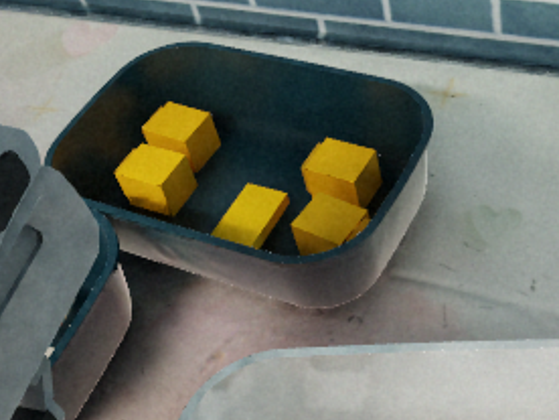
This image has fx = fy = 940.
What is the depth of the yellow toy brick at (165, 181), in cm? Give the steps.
Physical size ≈ 5.5 cm
Opposite edges: (117, 167), (194, 190)
Size in the image = sqrt((194 - 117)^2 + (190 - 167)^2) = 80 px
Depth = focal length * physical size / size in the image = 940 * 5.5 / 80 = 64.6 cm
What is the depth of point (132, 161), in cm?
65.4
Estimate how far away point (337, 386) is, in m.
0.500
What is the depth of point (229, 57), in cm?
67.3
